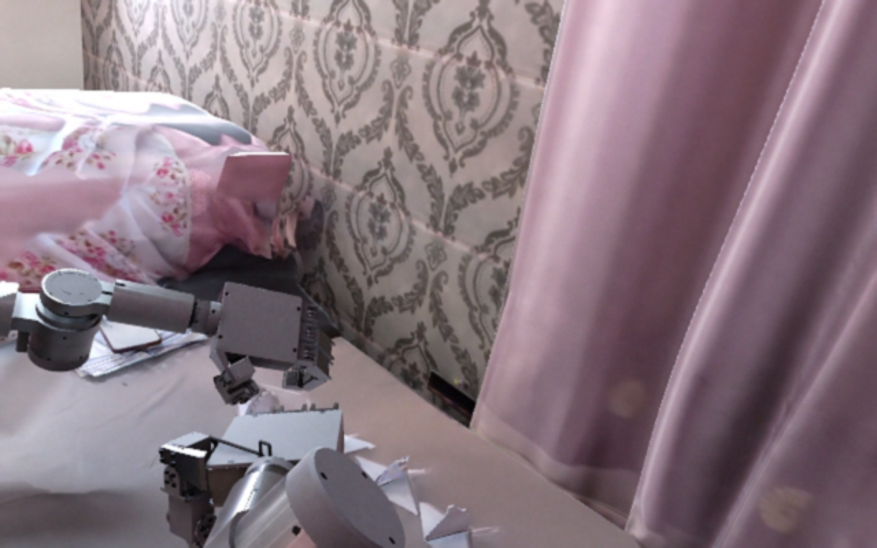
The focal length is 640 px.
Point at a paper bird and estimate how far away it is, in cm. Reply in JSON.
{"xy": [432, 525], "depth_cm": 85.6}
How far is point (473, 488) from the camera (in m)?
0.938
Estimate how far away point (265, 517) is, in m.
0.292
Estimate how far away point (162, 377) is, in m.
1.045
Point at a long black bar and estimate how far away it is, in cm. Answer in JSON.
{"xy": [463, 406], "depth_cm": 125.8}
